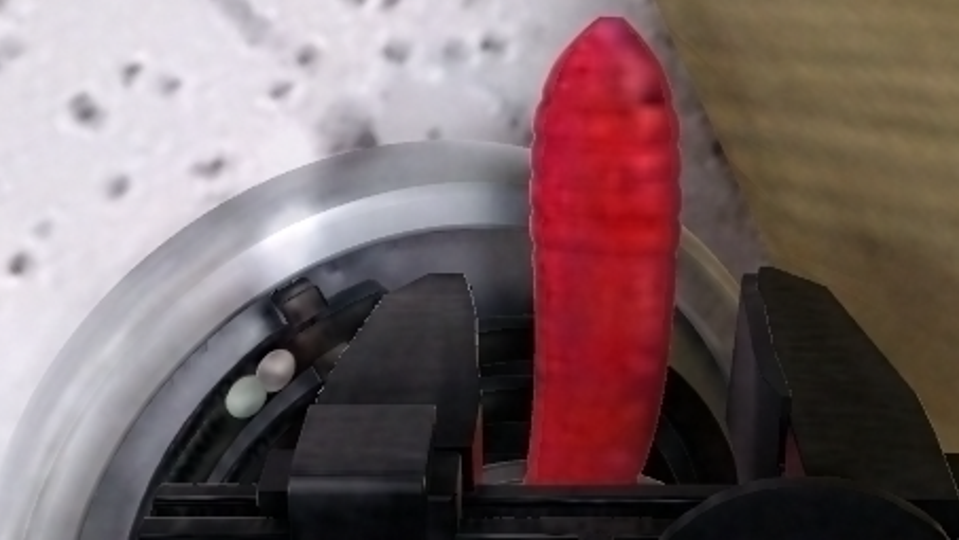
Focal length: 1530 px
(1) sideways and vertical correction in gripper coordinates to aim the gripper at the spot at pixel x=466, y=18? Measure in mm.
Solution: Left by 21 mm and up by 32 mm
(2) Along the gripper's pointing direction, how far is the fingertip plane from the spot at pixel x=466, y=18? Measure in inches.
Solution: 1.9 in
